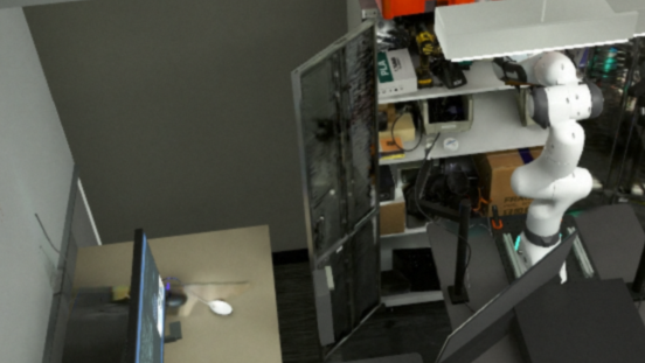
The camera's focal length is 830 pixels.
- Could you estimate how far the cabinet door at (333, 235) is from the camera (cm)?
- around 339cm
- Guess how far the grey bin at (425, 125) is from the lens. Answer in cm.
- around 349cm
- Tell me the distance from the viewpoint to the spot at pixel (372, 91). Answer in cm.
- around 315cm
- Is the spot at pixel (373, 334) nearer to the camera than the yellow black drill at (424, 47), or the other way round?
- the yellow black drill at (424, 47)
